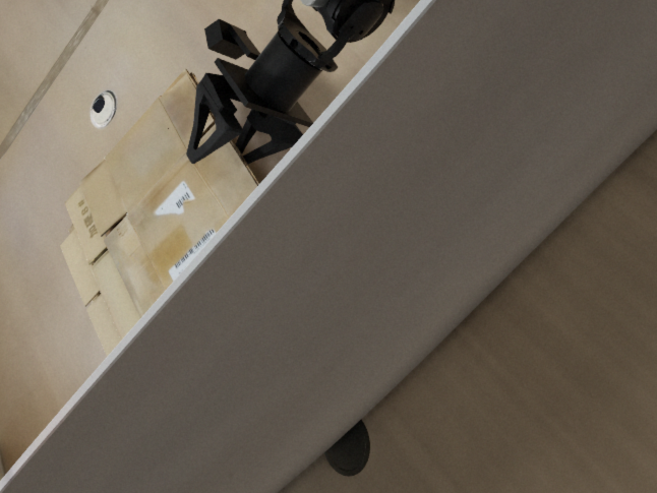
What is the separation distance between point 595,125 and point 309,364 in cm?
25.3

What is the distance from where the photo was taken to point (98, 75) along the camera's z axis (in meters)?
0.89

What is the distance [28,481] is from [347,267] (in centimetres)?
18.7

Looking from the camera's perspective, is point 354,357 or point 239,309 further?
point 354,357

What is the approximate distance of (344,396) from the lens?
0.51 meters

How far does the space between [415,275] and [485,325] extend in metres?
0.21

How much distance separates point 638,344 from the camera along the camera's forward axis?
51.6 centimetres

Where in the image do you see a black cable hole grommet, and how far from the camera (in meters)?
[352,448], 0.625 meters

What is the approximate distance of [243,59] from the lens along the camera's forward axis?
0.76 m

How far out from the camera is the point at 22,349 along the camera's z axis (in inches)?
35.26

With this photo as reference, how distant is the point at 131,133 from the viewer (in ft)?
2.31

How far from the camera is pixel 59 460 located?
0.916ft

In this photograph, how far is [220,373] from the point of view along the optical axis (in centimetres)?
31.9

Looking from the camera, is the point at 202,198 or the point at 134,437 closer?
the point at 134,437

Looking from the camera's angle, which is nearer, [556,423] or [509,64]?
[509,64]

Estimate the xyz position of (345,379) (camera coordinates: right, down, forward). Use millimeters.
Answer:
(13, 105, 471)

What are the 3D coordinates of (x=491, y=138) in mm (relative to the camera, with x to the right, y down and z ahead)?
(85, -57, 307)

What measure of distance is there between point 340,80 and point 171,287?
503mm
